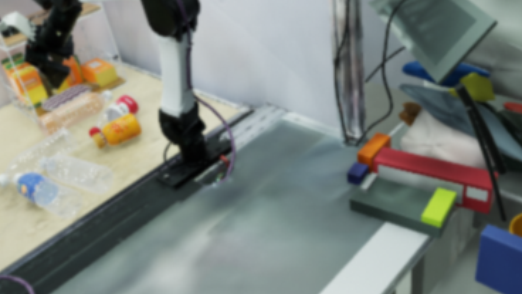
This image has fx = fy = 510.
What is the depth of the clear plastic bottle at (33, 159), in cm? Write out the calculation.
True size: about 18.7 cm
Endpoints: (5, 177), (73, 136)
Apparent size = sqrt((73 - 5)^2 + (177 - 136)^2) = 79 px
Depth = focal length * true size / apparent size = 510 * 18.7 / 79 = 120.7 cm
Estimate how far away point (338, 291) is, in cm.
84.5
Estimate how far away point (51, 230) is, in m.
1.092
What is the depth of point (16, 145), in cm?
141.1
